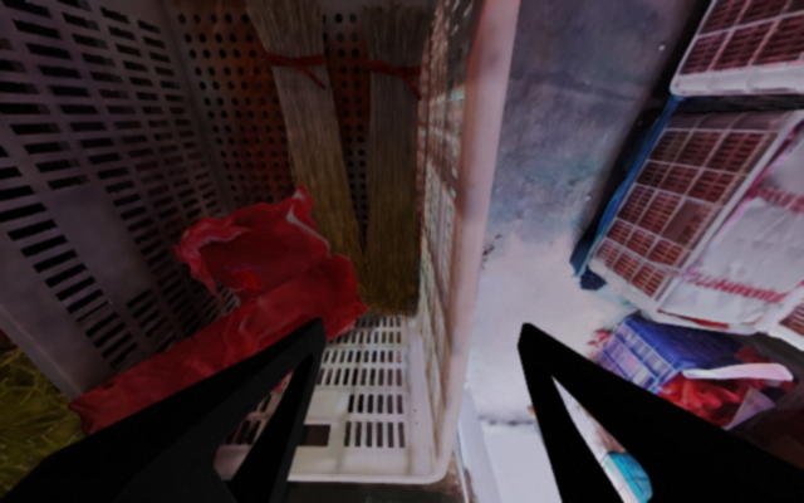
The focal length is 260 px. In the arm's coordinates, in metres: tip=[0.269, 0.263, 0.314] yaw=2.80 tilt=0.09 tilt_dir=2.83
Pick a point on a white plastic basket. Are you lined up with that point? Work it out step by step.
White plastic basket: pixel (68, 365)
Where the gripper would land: (401, 177)
Gap right in the image ≈ -0.346 m
Gap up in the image ≈ -0.132 m
Image right, in the arm's axes = (cos(yaw), sin(yaw)) = (cos(2.80), sin(2.80)) = (-0.942, 0.335)
Image up, in the arm's axes = (-sin(yaw), cos(yaw)) = (-0.335, -0.942)
Move = gap right × image right + gap up × image up = -0.346 × (-0.942, 0.335) + (-0.132) × (-0.335, -0.942) = (0.370, 0.008) m
New position = tip + move = (0.269, 0.263) + (0.370, 0.008) = (0.639, 0.271) m
Length of the move = √(0.370² + 0.008²) = 0.370 m
Lined up (within 0.02 m)? 0.370 ≥ 0.02, so no
